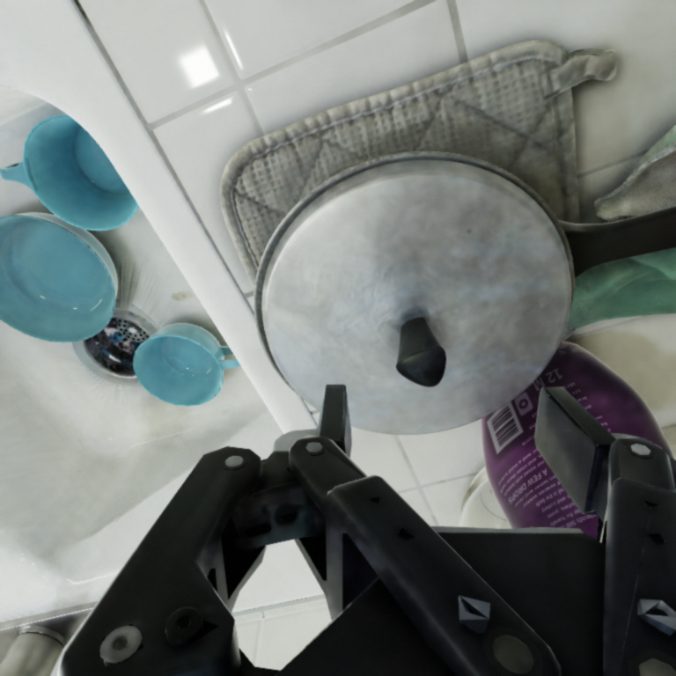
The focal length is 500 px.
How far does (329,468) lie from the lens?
11.0cm

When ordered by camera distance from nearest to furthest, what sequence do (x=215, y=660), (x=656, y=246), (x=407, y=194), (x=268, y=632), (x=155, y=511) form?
(x=215, y=660)
(x=407, y=194)
(x=656, y=246)
(x=268, y=632)
(x=155, y=511)

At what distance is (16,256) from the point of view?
0.530 metres

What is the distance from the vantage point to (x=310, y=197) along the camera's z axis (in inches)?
8.88

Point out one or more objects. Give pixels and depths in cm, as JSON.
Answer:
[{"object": "lid", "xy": [434, 266], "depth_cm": 22.9}, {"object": "small teal cup", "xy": [184, 359], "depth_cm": 60.4}, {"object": "pot", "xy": [613, 240], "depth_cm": 24.7}]

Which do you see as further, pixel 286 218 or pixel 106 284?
pixel 106 284

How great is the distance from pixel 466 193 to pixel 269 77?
0.125 metres

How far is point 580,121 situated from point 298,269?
0.571 ft

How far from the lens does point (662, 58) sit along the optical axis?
249 mm

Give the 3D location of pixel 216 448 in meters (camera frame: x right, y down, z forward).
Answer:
(-0.150, 0.137, 0.613)

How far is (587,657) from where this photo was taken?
0.223ft

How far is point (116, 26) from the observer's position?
24.6 cm

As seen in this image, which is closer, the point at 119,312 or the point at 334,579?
the point at 334,579

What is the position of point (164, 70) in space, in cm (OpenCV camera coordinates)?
(-9.0, -13.8, 25.6)

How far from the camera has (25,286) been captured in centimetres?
54.9

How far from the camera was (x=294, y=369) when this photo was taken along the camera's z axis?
26.6 cm

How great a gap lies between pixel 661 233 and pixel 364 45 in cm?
17.4

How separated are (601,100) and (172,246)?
0.839 ft
